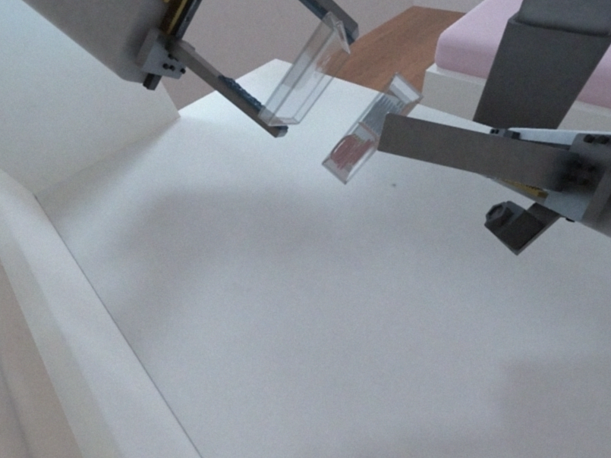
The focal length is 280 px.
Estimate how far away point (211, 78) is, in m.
0.184
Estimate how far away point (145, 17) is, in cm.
17.3
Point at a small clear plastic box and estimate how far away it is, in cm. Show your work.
Location: (366, 131)
Edges: (331, 173), (410, 83)
Apparent span = √((410 − 331)² + (173 − 83)²) = 120 px
True span ≈ 6.2 cm
Distance from the camera = focal length × true span ÷ apparent span = 280 × 6.2 ÷ 120 = 14.5 cm
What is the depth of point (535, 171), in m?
0.137
